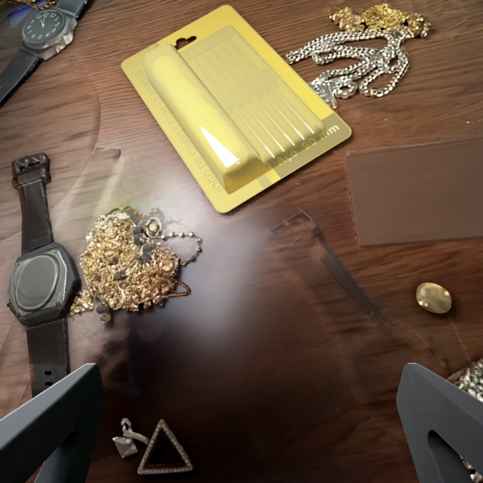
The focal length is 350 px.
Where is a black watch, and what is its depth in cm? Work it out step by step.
Position in the image: (46, 281)
Edges: (11, 274), (79, 276)
Apparent size = sqrt((79 - 11)^2 + (276 - 274)^2) = 68 px
Real size: about 3.6 cm
Depth = focal length * real size / apparent size = 350 * 3.6 / 68 = 18.5 cm
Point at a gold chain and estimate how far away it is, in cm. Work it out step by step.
Position in the image: (350, 19)
Edges: (328, 15), (427, 21)
Apparent size = sqrt((427 - 328)^2 + (21 - 15)^2) = 99 px
Real size: about 5.8 cm
Depth = focal length * real size / apparent size = 350 * 5.8 / 99 = 20.5 cm
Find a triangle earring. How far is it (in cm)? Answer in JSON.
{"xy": [128, 449], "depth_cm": 14.6}
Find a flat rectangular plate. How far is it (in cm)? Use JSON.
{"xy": [419, 200], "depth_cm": 17.0}
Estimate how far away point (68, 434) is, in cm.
7.2
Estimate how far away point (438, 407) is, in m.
0.072
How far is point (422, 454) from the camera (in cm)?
7.8
